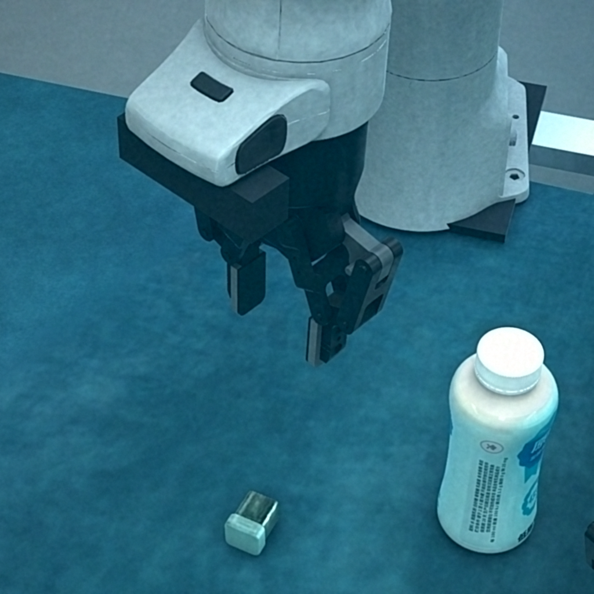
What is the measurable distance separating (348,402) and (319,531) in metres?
0.116

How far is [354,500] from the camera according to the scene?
1012 mm

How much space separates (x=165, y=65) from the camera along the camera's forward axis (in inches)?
27.09

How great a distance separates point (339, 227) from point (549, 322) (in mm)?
422

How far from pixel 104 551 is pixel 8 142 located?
0.442 metres

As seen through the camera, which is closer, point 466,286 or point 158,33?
point 466,286

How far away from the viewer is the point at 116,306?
3.745ft

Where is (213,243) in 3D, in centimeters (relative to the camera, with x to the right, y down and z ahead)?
(-6.7, -4.3, 119.1)

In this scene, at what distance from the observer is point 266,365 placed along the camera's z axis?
1.098 m

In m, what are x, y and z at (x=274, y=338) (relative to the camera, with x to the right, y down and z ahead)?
(-0.017, 0.032, 1.118)

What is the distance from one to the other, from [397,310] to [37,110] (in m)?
0.395

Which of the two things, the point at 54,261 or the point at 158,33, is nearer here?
the point at 54,261

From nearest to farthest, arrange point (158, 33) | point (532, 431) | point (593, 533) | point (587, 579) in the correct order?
point (593, 533), point (532, 431), point (587, 579), point (158, 33)

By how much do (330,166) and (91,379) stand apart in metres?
0.424

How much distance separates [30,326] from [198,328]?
12.9 cm

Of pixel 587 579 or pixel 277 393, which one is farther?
pixel 277 393

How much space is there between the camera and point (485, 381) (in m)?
0.881

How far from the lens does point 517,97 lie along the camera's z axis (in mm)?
1302

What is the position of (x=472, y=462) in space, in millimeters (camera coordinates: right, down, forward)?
(110, 104, 920)

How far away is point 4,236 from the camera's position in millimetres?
1196

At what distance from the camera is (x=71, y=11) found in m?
2.710

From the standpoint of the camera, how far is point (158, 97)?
0.677 metres

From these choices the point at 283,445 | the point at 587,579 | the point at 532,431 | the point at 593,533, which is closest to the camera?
the point at 593,533
